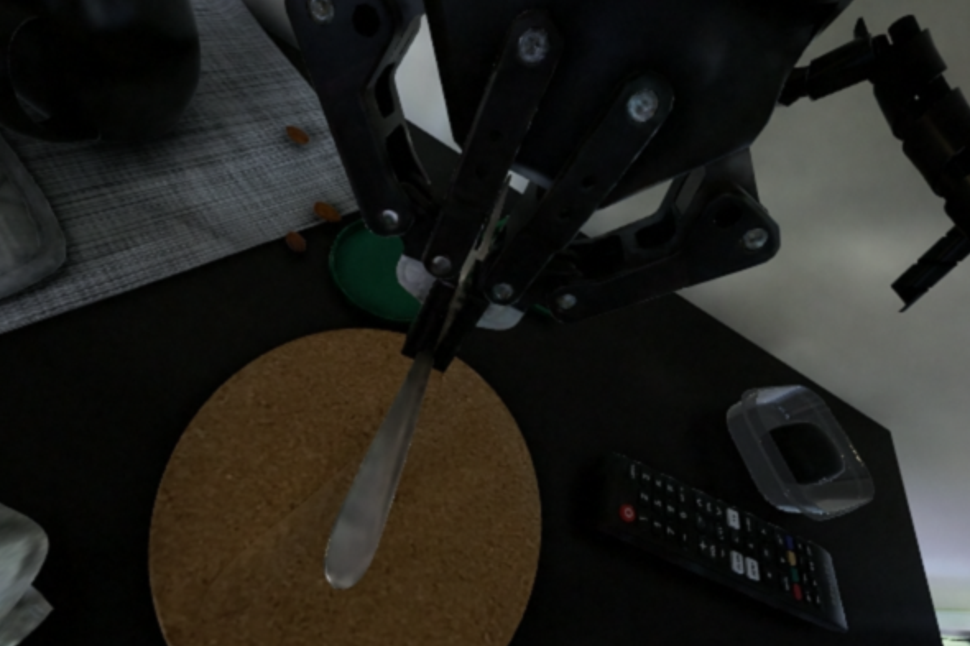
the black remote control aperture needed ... 47 mm
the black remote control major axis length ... 168 mm
